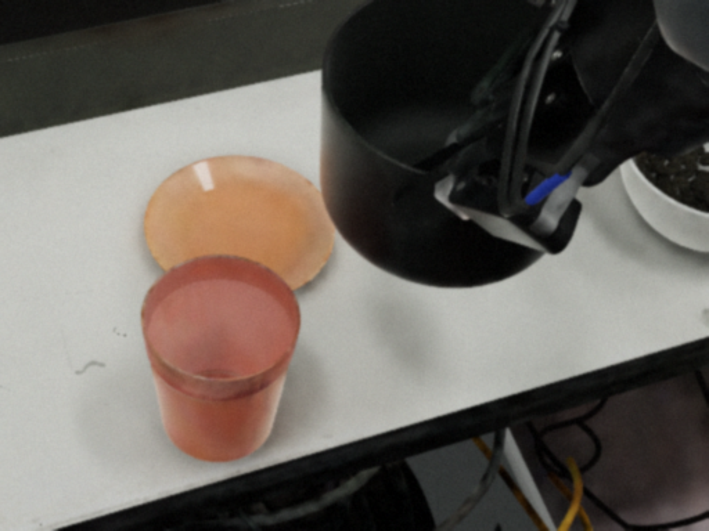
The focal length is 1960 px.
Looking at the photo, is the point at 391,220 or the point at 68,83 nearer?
the point at 391,220

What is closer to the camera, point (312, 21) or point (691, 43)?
point (691, 43)

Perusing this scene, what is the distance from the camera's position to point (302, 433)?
0.988m

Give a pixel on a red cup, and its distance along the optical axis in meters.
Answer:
[207, 397], 0.915 meters

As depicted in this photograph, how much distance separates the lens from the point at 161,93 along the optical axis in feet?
3.669

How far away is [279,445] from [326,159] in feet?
0.569

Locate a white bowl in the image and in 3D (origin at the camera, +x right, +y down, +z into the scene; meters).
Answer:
(690, 227), at (0.179, -0.020, 1.045)

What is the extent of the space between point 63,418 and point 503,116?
31.8 cm

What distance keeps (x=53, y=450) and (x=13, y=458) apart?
0.066ft

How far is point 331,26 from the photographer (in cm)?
112.6

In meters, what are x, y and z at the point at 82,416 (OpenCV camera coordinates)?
(-0.137, 0.076, 0.985)

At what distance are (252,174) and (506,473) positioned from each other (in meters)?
0.284

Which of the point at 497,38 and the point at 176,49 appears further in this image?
the point at 176,49

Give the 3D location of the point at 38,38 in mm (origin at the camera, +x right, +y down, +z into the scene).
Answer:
(-168, -121, 1039)

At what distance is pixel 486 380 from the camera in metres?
1.016

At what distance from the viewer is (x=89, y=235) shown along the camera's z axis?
41.71 inches

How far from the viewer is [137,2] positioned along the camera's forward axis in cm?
106.1

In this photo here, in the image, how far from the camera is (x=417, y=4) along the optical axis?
909mm

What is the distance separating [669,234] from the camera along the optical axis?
106.5 centimetres
